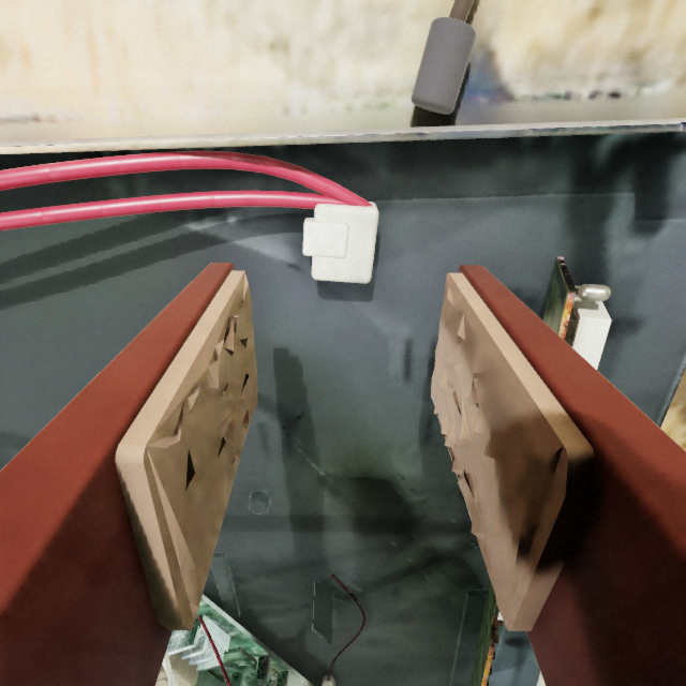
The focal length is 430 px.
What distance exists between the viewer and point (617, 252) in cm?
9.6

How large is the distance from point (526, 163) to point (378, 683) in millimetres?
214

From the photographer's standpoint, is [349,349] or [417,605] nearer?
[349,349]

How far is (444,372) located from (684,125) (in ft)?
0.191

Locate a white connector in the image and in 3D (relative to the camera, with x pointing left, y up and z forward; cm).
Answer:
(343, 253), at (0.0, 1.8, 8.6)

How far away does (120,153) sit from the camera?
8.5cm

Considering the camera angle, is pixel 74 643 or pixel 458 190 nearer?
pixel 74 643

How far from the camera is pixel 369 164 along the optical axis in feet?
0.284

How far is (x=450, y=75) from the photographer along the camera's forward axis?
7.7 cm

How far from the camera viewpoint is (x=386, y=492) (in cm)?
13.2

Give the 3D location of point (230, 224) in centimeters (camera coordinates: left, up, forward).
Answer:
(2.4, 2.5, 9.2)

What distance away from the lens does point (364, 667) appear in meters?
0.184

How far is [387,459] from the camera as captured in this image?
0.126 metres

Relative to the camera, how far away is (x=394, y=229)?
9.3 centimetres

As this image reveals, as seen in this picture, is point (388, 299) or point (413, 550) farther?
point (413, 550)

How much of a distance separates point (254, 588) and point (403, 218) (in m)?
0.139

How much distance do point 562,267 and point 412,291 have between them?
3.1 centimetres

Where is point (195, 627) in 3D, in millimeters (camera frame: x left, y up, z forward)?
(51, -99, 151)
